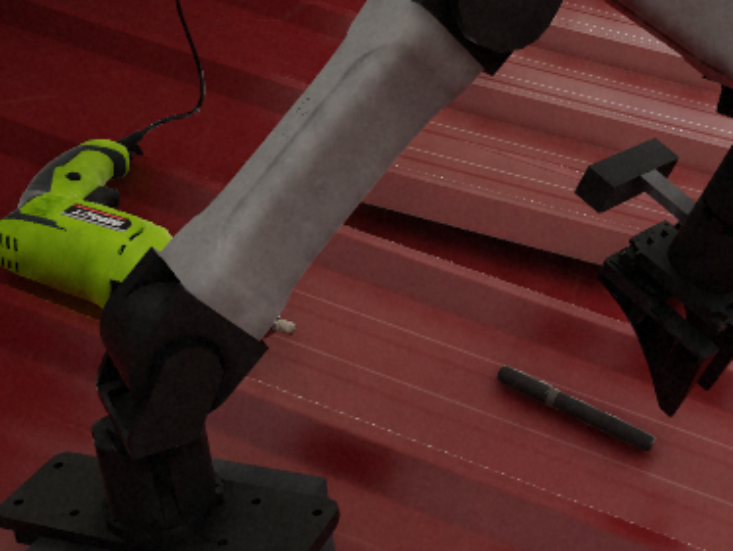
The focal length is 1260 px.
- the marker @ <583, 414>/point <20, 53> farther from lens: point <20, 53>
- depth at the black power cord @ <138, 136>: 124 centimeters
- the black power cord @ <138, 136> / point <610, 99> distance: 61 centimeters
